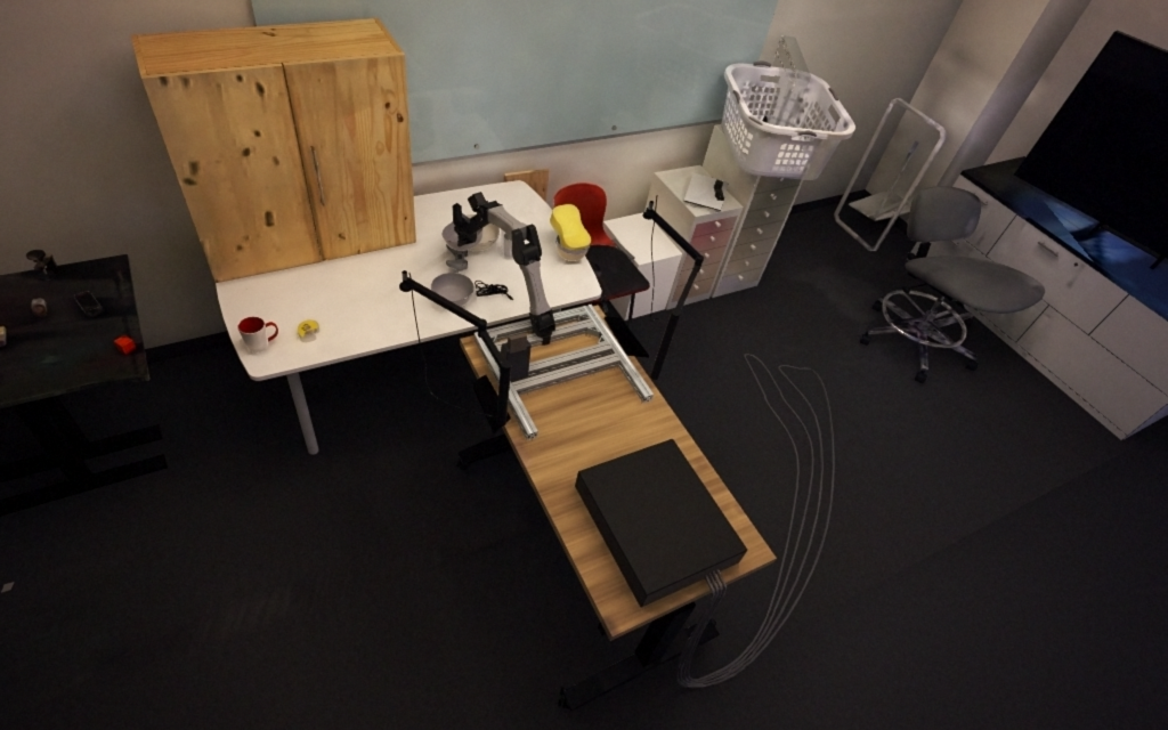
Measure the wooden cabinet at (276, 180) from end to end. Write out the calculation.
True size: about 87.8 cm
Endpoints: (266, 26), (282, 270)
Size in the image = sqrt((282 - 266)^2 + (270 - 26)^2) = 245 px
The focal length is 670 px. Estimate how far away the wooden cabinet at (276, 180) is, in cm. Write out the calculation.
Distance = focal length * true size / size in the image = 670 * 87.8 / 245 = 240.1 cm
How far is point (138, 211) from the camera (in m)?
2.680
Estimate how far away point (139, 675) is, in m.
2.321
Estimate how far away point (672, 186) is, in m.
3.638
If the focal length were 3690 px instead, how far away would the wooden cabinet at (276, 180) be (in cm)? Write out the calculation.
Distance = focal length * true size / size in the image = 3690 * 87.8 / 245 = 1322.4 cm
